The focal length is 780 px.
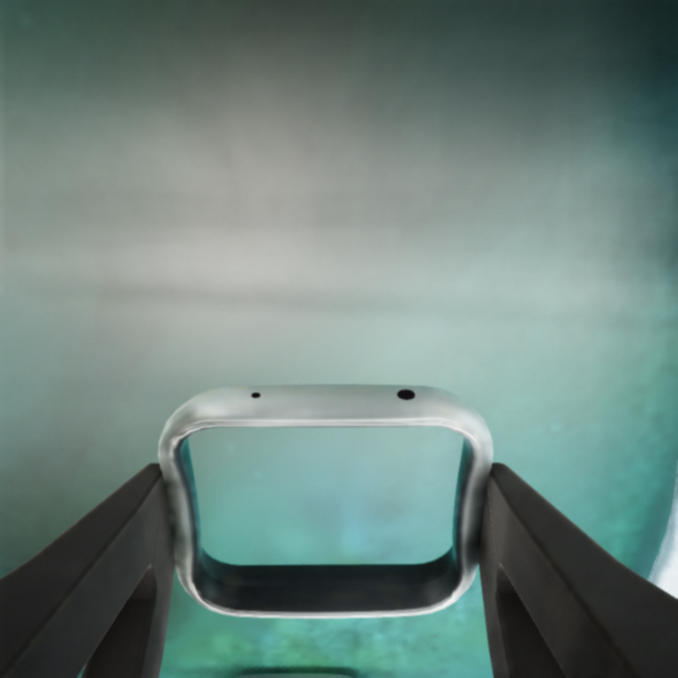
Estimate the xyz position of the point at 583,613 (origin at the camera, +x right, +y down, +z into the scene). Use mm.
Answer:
(22, 25, 71)

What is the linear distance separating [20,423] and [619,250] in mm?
134

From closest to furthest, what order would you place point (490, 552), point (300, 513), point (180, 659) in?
point (490, 552)
point (300, 513)
point (180, 659)

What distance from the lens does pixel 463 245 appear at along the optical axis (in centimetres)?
15.4

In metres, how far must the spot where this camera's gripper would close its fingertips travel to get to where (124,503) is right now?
0.032

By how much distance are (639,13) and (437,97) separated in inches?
1.42

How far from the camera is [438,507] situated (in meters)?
0.189

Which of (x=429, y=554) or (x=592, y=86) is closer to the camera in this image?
(x=592, y=86)

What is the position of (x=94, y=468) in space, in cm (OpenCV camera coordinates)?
(-5.7, 3.0, 18.3)

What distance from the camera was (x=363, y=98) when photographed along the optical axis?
5.50 inches

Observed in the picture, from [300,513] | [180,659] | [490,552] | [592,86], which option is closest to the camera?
[490,552]

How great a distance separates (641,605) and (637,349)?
10.4cm

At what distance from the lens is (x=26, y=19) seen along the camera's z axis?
0.133m

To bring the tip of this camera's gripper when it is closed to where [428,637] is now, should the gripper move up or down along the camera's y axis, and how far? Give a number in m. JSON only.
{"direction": "down", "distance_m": 0.058}

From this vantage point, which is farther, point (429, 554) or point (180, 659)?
point (180, 659)

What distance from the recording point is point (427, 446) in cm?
17.9

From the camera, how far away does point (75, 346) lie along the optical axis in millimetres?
166

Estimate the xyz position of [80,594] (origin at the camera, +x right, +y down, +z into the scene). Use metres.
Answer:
(-0.025, 0.025, 0.077)

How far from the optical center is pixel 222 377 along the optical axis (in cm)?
17.0

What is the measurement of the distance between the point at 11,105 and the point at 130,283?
0.129 ft

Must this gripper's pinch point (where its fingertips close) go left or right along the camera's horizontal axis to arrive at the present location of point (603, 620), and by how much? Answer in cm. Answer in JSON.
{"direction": "right", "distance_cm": 2.5}

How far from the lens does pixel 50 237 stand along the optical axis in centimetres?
15.4

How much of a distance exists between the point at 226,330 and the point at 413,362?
4.0 cm

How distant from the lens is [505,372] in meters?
0.169

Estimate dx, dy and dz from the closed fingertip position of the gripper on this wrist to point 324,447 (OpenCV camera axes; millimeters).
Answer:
(-2, 2, 63)

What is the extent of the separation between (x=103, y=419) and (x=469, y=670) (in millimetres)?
124

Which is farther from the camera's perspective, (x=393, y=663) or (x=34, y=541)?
(x=393, y=663)
